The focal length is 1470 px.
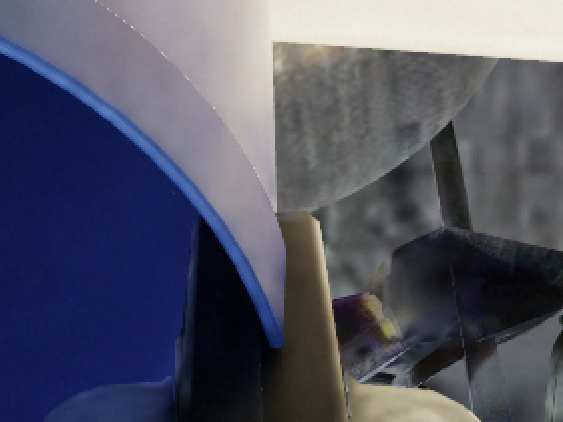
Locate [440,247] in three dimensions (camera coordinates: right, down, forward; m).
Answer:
(0.066, 0.015, 0.614)

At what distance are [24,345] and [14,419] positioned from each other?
15mm

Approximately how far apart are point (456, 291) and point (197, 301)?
0.46 m

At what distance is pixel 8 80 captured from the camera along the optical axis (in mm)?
260

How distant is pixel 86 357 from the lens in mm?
201

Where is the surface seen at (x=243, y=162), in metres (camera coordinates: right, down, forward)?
(-0.003, -0.004, 0.134)

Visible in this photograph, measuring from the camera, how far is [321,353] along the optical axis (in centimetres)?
12.6

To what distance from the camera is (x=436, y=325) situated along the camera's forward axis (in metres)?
0.57

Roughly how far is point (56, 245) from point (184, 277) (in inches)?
1.23

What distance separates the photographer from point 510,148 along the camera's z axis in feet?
4.73

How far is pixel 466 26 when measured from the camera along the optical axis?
1.069 feet

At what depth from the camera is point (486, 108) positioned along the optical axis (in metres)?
1.42

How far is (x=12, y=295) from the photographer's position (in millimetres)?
215

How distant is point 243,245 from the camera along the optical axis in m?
0.12

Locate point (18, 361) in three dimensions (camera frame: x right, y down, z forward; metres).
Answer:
(-0.037, 0.021, 0.203)
